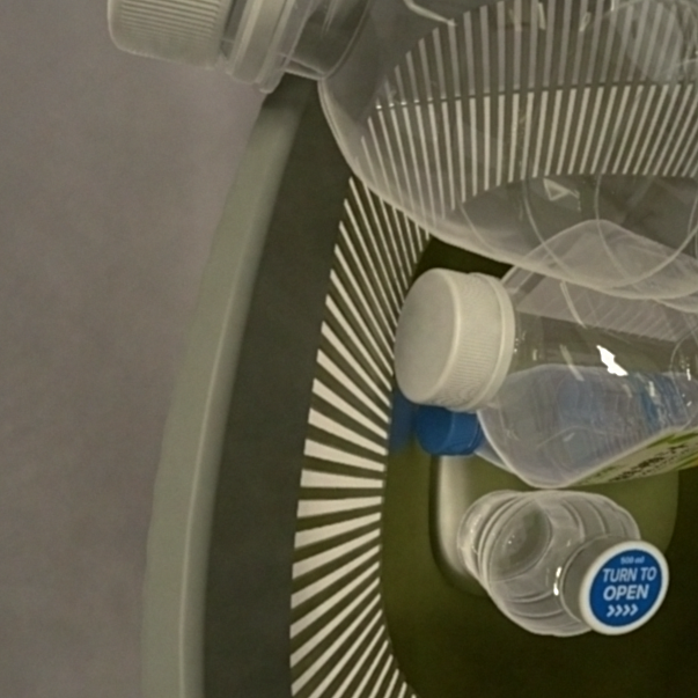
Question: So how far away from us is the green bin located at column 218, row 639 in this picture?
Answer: 4.0 cm

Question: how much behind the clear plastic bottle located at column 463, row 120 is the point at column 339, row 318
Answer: 34.2 cm

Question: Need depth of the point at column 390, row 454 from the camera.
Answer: 15.3 cm

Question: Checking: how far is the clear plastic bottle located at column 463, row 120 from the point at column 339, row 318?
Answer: 34.2 cm

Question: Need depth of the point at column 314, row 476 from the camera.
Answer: 34.6 cm

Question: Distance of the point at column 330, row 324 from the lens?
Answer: 8.7 cm

